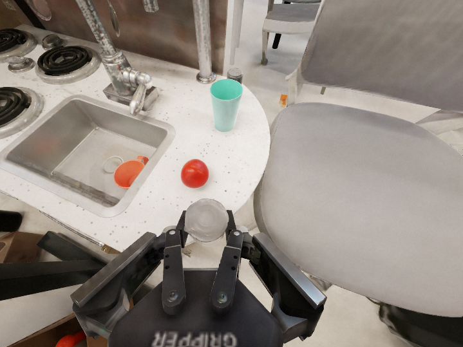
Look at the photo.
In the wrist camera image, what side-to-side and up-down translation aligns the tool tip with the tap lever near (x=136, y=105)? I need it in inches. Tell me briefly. Move the gripper 4.9in to the left and 5.2in up.
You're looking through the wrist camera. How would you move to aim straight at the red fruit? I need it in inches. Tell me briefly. 0.8in to the left and 1.4in up in the gripper's frame.
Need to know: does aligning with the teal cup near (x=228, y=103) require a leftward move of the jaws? no
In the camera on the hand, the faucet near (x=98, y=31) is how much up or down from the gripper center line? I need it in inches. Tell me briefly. 8.8in up.
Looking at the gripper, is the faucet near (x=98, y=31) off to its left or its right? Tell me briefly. The faucet near (x=98, y=31)? left.
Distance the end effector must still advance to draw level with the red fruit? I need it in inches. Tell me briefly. 1.5in more.
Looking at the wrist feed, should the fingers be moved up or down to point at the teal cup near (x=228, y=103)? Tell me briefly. Nudge it up.
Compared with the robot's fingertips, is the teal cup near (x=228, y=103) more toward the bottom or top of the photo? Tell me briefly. The teal cup near (x=228, y=103) is closer to the top edge than the robot's fingertips.
